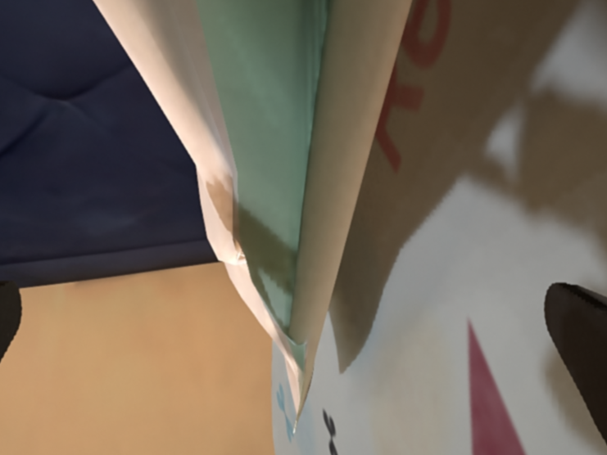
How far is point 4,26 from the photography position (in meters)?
0.591

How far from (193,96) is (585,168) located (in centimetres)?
14.1

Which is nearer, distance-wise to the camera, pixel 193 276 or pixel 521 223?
pixel 521 223

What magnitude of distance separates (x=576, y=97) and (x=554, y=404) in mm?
104

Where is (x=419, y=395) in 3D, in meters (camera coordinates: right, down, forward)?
(0.060, 0.087, 0.310)

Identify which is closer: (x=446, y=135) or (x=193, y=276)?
(x=446, y=135)

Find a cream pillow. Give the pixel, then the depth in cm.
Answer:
[255, 79], 4.3 cm

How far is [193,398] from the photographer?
1025 millimetres

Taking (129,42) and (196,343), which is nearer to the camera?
(129,42)

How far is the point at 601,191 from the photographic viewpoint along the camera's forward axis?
0.555 ft

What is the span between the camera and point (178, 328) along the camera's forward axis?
106.8 centimetres

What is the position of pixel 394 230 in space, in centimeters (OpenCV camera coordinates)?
(4.6, 0.1, 30.5)

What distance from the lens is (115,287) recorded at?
107.7 centimetres

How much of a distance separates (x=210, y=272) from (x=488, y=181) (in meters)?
0.940

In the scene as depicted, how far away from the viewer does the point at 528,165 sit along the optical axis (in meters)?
0.197

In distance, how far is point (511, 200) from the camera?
20.9 centimetres

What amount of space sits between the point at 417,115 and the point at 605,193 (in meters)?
0.108

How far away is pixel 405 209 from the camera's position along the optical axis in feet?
0.946
